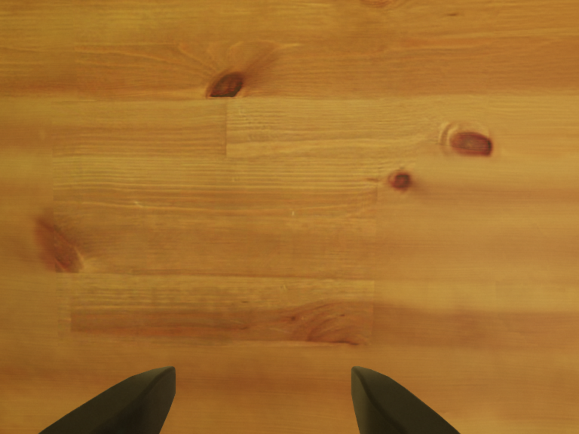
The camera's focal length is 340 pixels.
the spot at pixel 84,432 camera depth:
10.2 centimetres
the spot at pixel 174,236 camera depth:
26.4 centimetres
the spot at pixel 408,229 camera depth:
25.3 centimetres
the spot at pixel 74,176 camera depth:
27.3 centimetres
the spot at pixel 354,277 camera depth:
25.3 centimetres
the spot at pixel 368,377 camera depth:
13.6 centimetres
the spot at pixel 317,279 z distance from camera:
25.5 centimetres
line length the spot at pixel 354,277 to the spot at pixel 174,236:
14.2 centimetres
